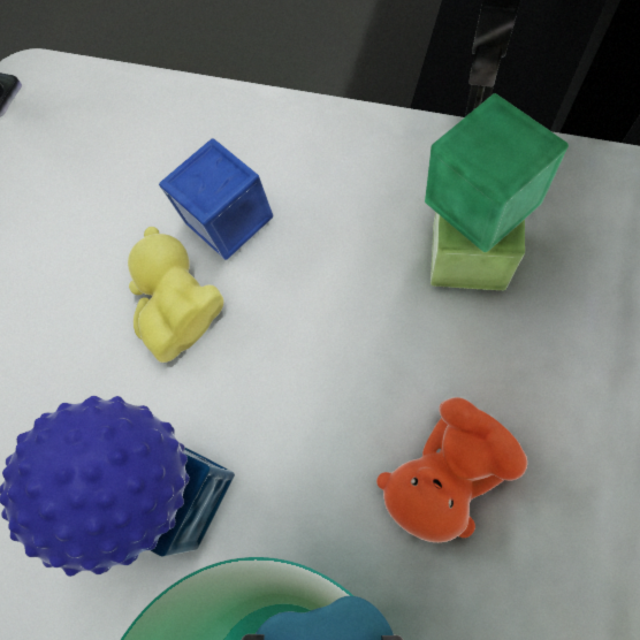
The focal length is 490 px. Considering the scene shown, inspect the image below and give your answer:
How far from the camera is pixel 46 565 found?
0.742 feet

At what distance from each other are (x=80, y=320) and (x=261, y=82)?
1.095m

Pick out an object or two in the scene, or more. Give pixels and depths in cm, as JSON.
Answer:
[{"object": "orange-red toy", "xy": [435, 501], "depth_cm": 27.4}, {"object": "purple ball", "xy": [94, 452], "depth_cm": 21.6}, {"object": "yellow toy", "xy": [157, 276], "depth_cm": 35.7}, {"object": "light green block", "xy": [493, 272], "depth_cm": 33.4}, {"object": "green cube", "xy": [517, 158], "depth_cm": 27.2}, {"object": "blue block", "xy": [215, 174], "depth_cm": 36.1}]

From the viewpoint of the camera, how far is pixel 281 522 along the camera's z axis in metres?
0.317

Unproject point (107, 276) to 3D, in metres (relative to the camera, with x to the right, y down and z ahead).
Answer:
(-0.173, -0.035, 0.403)

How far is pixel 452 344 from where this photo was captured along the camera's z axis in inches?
13.66

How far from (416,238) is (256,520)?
0.236 metres

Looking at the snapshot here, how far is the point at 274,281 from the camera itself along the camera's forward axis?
383 millimetres

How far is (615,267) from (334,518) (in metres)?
0.267

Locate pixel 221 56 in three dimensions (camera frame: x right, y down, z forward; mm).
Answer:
(-263, -704, 1347)

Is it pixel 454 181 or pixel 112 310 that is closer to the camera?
pixel 454 181

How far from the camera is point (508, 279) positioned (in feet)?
1.112

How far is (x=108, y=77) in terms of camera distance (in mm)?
487

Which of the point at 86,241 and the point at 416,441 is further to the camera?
the point at 86,241

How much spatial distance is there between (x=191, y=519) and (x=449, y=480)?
0.154 m

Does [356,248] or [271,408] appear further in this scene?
[356,248]

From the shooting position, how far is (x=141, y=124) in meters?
0.459

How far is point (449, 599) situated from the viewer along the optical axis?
0.947 feet
